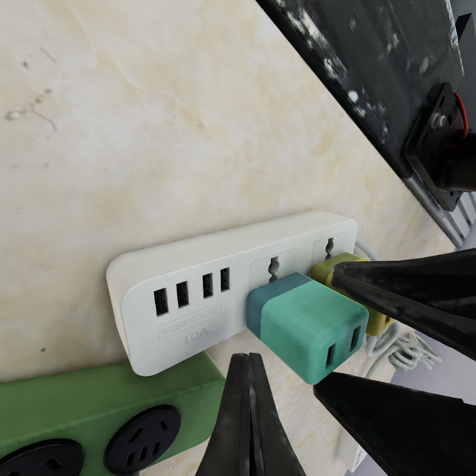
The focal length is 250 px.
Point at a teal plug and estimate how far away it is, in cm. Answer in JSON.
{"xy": [286, 322], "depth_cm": 11.0}
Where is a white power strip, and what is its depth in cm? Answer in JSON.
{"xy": [206, 291], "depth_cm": 11.9}
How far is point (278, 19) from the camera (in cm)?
13.8
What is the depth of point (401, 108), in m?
0.224
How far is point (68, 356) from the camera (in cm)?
12.1
